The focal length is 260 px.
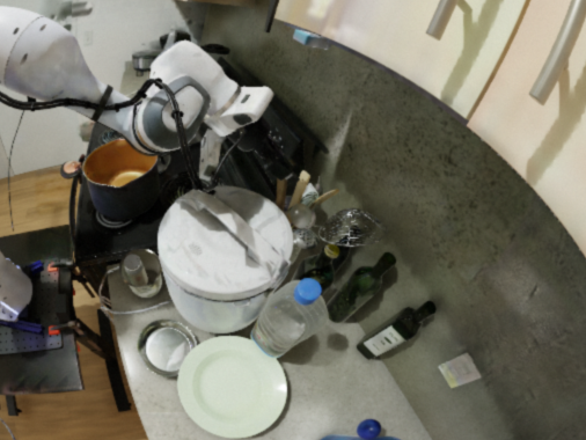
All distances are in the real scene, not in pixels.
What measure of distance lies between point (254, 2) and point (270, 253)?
1070 millimetres

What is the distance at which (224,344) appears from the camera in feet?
1.693

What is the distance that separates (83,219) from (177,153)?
0.436m

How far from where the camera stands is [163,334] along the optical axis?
50.5cm

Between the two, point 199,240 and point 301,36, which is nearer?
point 301,36

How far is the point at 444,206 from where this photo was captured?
0.419 metres

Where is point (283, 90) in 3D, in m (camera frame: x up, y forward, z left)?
(0.432, 0.788, 0.032)

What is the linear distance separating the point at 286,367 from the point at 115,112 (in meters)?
0.635

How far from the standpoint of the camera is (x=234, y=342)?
1.724ft

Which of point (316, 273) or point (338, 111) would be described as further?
point (338, 111)

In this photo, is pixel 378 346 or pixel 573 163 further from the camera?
pixel 378 346

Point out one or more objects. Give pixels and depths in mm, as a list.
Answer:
- clear plastic bottle (285, 321): 405 mm
- white cylindrical container (204, 261): 404 mm
- pot (116, 176): 699 mm
- dark green glass bottle (349, 293): 569 mm
- white plate (210, 394): 445 mm

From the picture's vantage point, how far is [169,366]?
0.460m

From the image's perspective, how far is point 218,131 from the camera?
1.339 feet

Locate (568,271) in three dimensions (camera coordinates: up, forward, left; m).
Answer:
(-0.082, 0.225, -0.419)

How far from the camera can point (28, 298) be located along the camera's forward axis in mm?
430

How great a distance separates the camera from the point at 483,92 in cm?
13.1

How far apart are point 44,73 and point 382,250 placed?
27.26 inches
